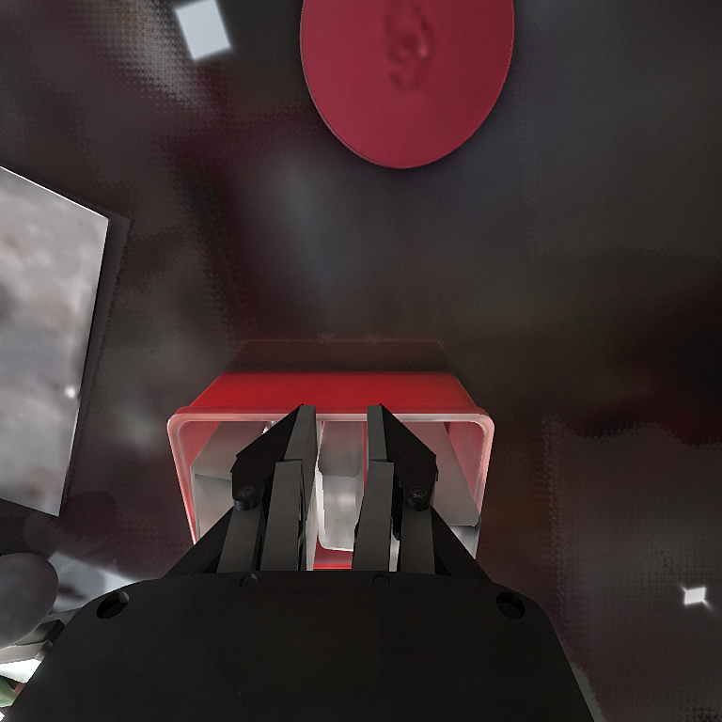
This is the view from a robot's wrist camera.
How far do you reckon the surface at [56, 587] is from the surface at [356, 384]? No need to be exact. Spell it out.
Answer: twenty-five centimetres
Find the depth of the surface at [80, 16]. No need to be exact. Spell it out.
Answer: fifteen centimetres
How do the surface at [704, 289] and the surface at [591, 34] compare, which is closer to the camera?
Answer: the surface at [591, 34]
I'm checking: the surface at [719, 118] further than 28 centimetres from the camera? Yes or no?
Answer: no
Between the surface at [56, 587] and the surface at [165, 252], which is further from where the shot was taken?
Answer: the surface at [56, 587]
